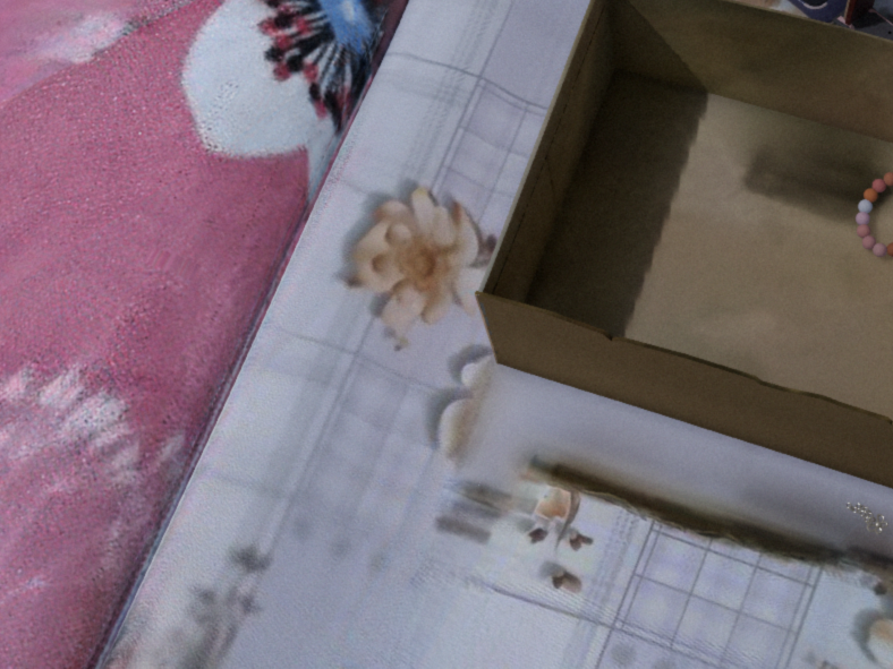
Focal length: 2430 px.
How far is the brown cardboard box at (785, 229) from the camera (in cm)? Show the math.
True size: about 25.8 cm
Edges: (721, 433), (849, 28)
Size in the image = sqrt((849 - 721)^2 + (433 - 28)^2) = 425 px
Distance = focal length * true size / size in the image = 2430 * 25.8 / 425 = 147.5 cm
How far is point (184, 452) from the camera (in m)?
1.52
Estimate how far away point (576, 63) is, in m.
1.50
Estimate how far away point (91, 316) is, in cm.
152.0
